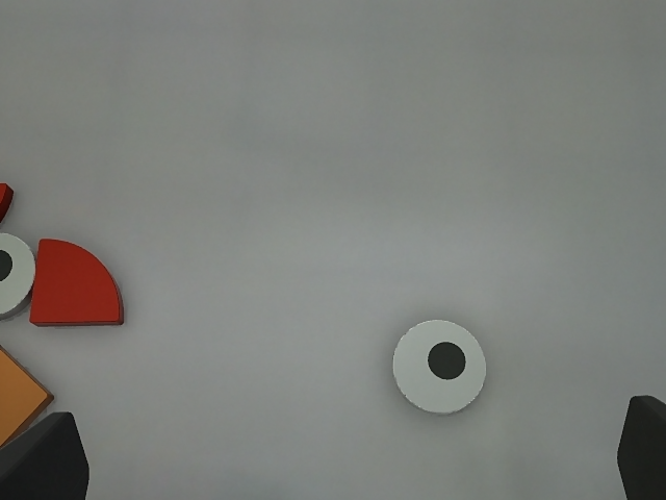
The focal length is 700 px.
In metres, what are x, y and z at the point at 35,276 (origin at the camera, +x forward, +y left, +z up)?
(0.195, 0.083, -0.007)

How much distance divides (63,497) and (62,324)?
9.7 centimetres

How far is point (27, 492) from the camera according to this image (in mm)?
92

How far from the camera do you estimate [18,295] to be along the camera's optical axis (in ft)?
0.634

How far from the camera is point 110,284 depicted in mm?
194

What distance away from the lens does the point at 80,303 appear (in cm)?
19.2

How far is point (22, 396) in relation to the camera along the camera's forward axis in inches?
7.25

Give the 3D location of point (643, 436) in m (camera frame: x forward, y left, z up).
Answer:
(0.102, -0.045, -0.027)

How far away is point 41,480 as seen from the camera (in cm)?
9.6

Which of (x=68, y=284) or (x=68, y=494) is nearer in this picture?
(x=68, y=494)

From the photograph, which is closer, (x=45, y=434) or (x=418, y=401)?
(x=45, y=434)

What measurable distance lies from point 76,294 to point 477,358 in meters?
0.111

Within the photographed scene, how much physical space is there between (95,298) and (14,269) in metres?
0.025

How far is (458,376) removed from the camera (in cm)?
18.6

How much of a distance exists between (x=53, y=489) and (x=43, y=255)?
0.110 metres

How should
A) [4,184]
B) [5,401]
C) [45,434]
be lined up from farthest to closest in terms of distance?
1. [4,184]
2. [5,401]
3. [45,434]

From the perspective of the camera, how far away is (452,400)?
18.4 centimetres
